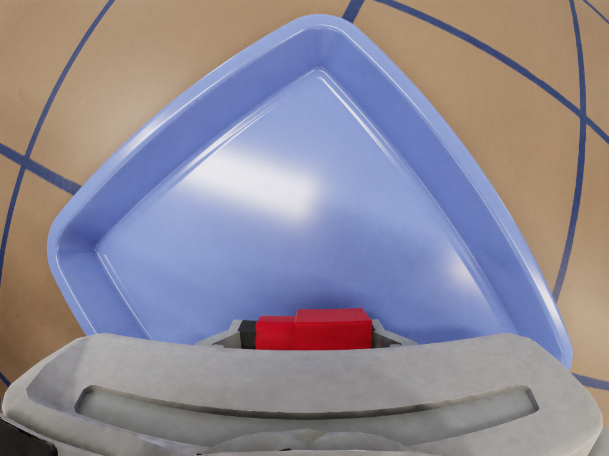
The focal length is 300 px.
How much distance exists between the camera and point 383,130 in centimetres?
18.4

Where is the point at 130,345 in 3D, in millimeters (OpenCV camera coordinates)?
(-69, 47, 100)

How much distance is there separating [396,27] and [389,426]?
9.91 inches

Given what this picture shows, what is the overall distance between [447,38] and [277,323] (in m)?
0.246

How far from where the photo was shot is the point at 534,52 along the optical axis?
0.633 feet

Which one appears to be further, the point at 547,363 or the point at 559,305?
the point at 559,305

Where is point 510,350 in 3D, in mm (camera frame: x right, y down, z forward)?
(81, 48, 93)

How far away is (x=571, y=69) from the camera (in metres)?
0.192

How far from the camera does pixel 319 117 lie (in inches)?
7.40

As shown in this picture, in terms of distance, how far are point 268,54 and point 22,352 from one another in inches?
13.48

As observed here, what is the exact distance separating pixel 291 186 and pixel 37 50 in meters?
0.338

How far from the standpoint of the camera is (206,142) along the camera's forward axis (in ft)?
0.608

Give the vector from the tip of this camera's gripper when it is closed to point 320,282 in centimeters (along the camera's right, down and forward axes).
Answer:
(0.9, -2.4, 2.2)

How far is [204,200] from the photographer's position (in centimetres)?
18.6

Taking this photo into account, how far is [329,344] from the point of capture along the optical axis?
13.9 centimetres

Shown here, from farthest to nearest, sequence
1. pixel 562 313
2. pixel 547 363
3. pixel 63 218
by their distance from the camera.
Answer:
pixel 562 313, pixel 63 218, pixel 547 363

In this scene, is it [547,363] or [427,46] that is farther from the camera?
[427,46]

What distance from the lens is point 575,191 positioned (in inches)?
7.36

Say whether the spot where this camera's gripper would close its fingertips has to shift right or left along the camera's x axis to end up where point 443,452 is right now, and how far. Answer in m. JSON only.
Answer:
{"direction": "right", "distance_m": 0.032}

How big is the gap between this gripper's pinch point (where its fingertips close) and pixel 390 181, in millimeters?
106

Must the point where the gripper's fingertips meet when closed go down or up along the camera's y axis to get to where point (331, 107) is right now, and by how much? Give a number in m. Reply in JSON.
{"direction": "up", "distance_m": 0.138}

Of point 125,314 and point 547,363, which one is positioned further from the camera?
point 125,314

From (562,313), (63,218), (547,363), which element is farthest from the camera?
(562,313)

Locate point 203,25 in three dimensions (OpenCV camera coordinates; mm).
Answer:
(-81, -163, 195)

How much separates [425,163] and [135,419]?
0.626 ft

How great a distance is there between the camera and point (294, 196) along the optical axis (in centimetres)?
18.6

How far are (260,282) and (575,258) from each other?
26.0cm
